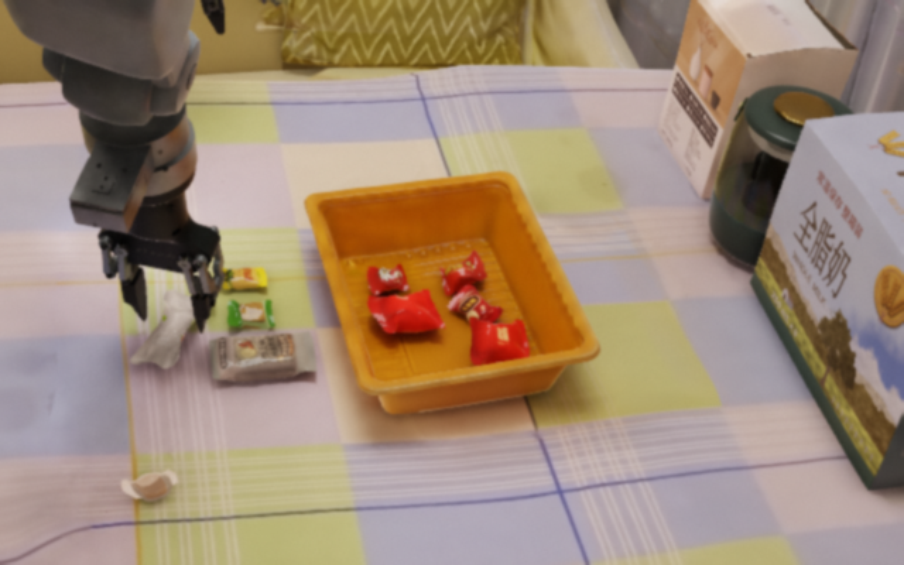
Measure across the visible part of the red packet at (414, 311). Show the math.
Real size ≈ 5.6 cm
Edges: (374, 315), (436, 309)
Size in the image = sqrt((436 - 374)^2 + (315 - 309)^2) = 62 px
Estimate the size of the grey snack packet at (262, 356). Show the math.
Real size ≈ 8.7 cm
Edges: (210, 360), (314, 353)
Size in the image = sqrt((314 - 210)^2 + (360 - 353)^2) = 104 px
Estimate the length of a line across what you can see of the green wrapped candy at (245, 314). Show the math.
Real size ≈ 3.8 cm
Edges: (228, 314), (272, 314)
Size in the image = 272 - 228 = 44 px
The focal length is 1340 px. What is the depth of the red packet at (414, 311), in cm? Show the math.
Distance from the camera = focal length * real size / size in the image = 1340 * 5.6 / 62 = 121.0 cm
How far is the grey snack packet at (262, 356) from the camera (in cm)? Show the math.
Distance from the camera = focal length * real size / size in the image = 1340 * 8.7 / 104 = 112.1 cm
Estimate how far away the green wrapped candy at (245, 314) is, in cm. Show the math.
Distance from the camera = focal length * real size / size in the image = 1340 * 3.8 / 44 = 115.7 cm
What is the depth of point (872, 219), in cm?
107.6
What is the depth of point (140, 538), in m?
0.992
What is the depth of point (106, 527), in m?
0.997
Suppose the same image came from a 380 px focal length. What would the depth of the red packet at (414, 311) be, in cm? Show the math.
Distance from the camera = focal length * real size / size in the image = 380 * 5.6 / 62 = 34.3 cm
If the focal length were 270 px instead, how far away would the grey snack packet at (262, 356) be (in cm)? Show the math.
Distance from the camera = focal length * real size / size in the image = 270 * 8.7 / 104 = 22.6 cm
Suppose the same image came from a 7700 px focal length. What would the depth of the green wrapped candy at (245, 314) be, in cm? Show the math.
Distance from the camera = focal length * real size / size in the image = 7700 * 3.8 / 44 = 665.0 cm
